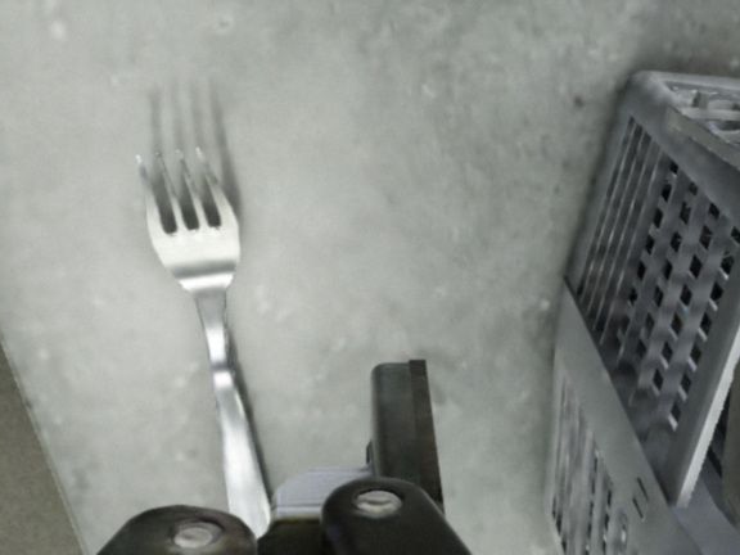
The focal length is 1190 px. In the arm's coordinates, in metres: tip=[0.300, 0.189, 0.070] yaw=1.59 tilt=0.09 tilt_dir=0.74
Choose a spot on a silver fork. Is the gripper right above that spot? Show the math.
Silver fork: at (220, 248)
Going straight down, the gripper lands at: (430, 108)
Gap right in the picture ≈ -0.058 m
Gap up in the picture ≈ -0.039 m
Picture right, in the arm's axes = (cos(yaw), sin(yaw)) = (cos(1.59), sin(1.59)) = (-0.019, 1.000)
Picture up, in the arm's axes = (-sin(yaw), cos(yaw)) = (-1.000, -0.019)
Move = gap right × picture right + gap up × picture up = -0.058 × (-0.019, 1.000) + (-0.039) × (-1.000, -0.019) = (0.040, -0.057) m
Target = tip + move = (0.300, 0.189) + (0.040, -0.057) = (0.340, 0.132) m
Distance to move = √(0.040² + (-0.057)²) = 0.070 m
Lined up (within 0.02 m)? 0.070 ≥ 0.02, so no
